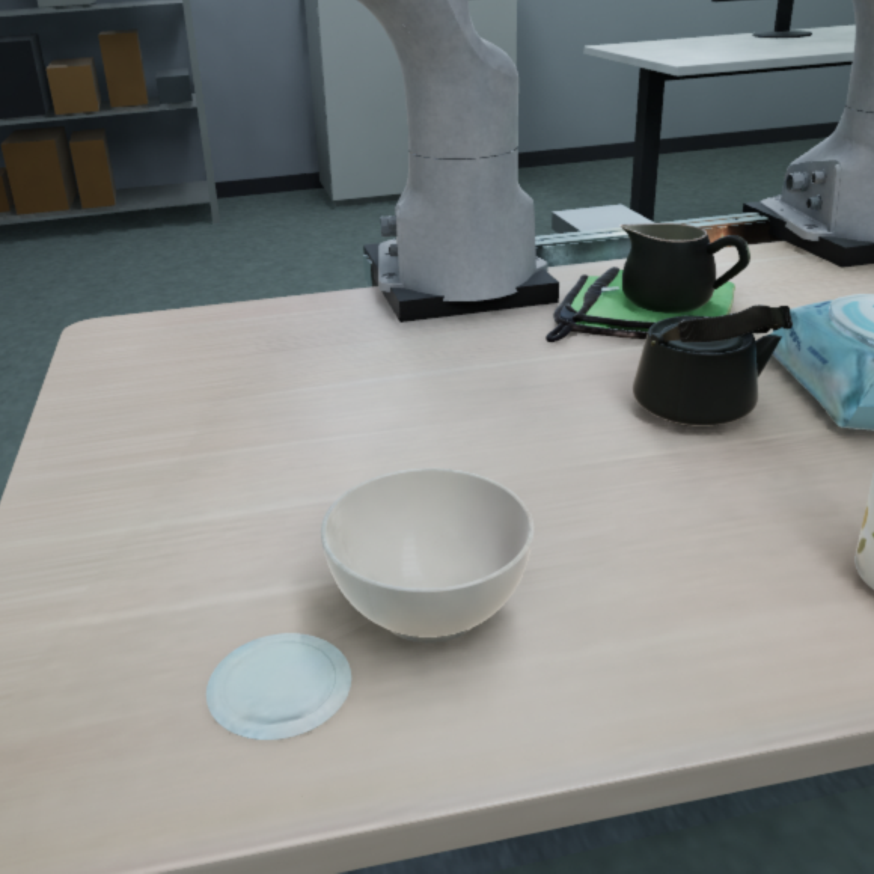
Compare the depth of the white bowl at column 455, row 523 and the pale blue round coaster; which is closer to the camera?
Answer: pale blue round coaster
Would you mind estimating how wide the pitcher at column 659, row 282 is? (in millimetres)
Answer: 110
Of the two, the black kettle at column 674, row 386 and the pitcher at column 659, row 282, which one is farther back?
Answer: pitcher
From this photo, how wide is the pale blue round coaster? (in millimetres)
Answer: 76
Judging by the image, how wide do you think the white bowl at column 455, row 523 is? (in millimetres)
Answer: 106
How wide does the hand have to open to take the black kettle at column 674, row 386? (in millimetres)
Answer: 104
